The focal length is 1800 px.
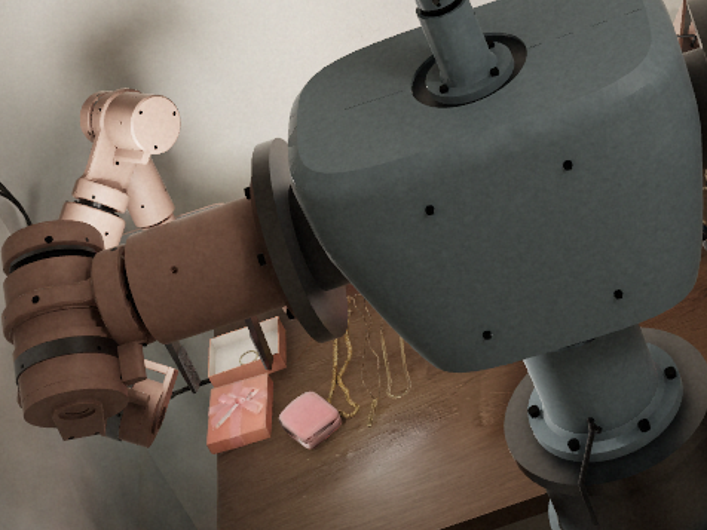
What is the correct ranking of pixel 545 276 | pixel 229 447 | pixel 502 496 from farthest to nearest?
pixel 229 447, pixel 502 496, pixel 545 276

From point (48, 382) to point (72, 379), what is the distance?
19mm

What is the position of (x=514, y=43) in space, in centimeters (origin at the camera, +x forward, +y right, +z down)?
(135.5, 12.2, -16.7)

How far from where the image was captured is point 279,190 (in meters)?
1.384

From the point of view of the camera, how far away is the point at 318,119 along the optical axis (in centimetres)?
136.2

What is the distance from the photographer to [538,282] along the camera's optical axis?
4.417 feet

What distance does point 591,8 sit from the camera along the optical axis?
133.9cm

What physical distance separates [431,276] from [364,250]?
55mm

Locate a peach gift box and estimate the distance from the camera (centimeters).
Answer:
(233, 414), 200.4 centimeters

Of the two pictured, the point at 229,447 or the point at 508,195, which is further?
the point at 229,447

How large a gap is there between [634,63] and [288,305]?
32.9 centimetres

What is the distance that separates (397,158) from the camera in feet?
4.220

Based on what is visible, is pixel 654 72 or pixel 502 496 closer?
pixel 654 72

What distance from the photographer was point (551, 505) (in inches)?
64.80

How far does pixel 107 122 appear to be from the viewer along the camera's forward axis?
1817 mm

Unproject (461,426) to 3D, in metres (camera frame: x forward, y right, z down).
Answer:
(1.877, 0.112, 0.168)

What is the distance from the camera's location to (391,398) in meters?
1.952

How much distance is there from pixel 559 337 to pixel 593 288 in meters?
0.053

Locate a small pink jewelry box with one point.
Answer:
(306, 419)
